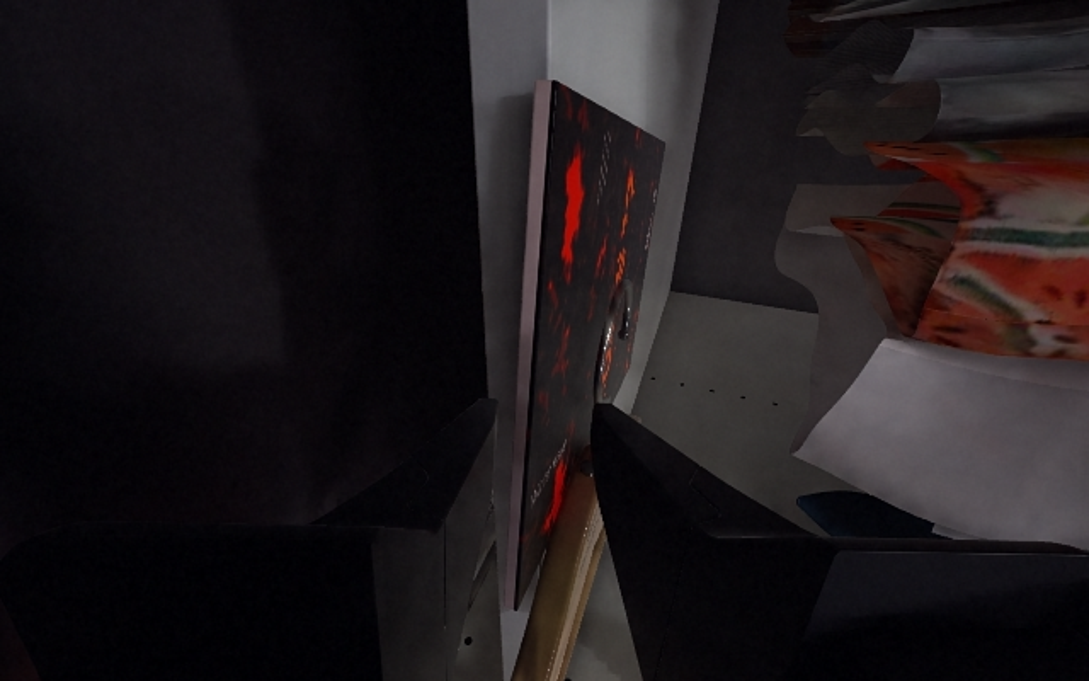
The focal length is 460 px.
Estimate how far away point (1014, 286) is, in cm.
17.3
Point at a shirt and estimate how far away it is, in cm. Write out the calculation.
Pixel: (1013, 101)
Endpoints: (940, 78), (945, 142)
Size in pixels = √((945 - 940)² + (142 - 78)²) = 64 px
Physical size ≈ 2.6 cm
Distance = focal length · physical size / size in pixels = 460 · 2.6 / 64 = 18.7 cm
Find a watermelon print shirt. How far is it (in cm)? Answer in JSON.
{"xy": [986, 246], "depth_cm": 17.2}
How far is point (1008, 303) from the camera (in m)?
0.176
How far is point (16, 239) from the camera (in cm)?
10.7
